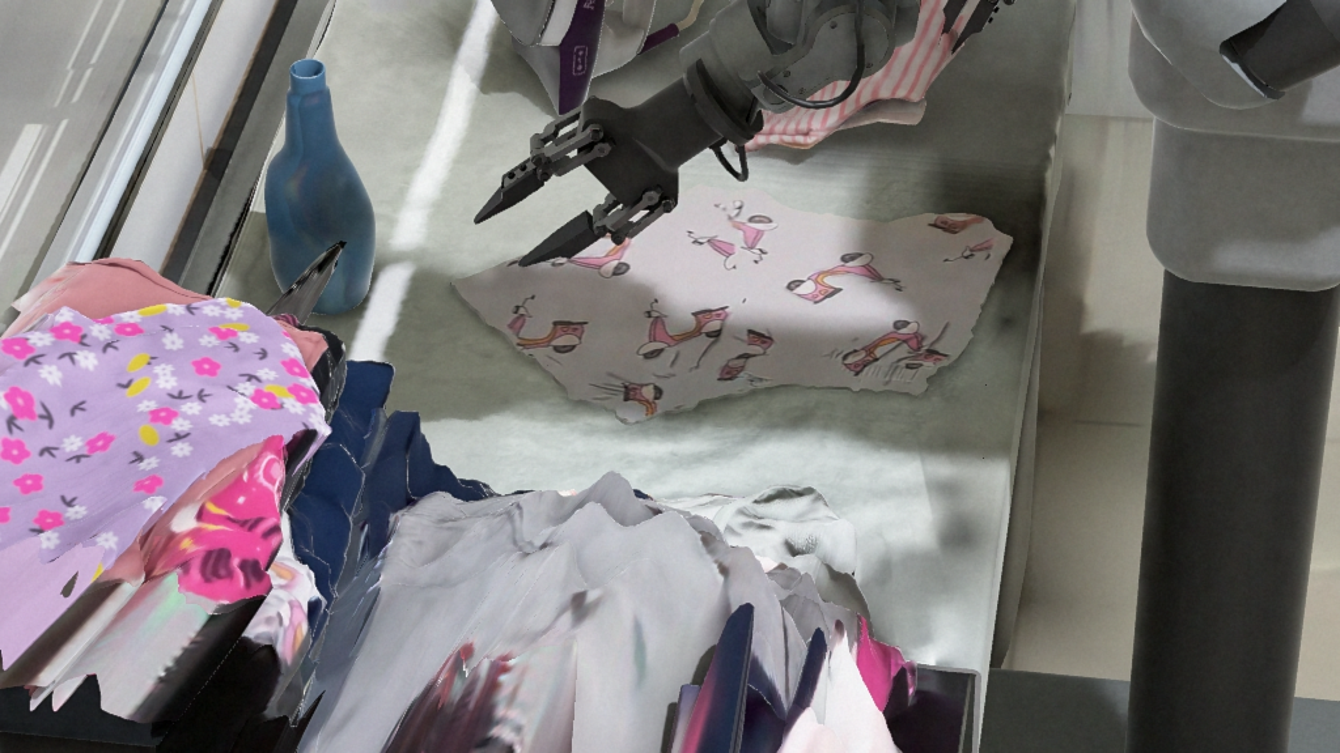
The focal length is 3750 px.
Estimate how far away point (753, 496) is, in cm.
258.4
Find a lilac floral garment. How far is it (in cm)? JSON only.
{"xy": [119, 416], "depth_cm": 229.1}
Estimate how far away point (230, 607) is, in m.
2.205
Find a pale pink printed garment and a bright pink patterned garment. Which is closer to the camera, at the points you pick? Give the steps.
Pale pink printed garment: pixel (617, 327), depth ≈ 279.2 cm
Bright pink patterned garment: pixel (208, 582), depth ≈ 220.9 cm
Compare the depths: 220.9 < 279.2
Closer to the camera: bright pink patterned garment
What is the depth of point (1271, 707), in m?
2.927
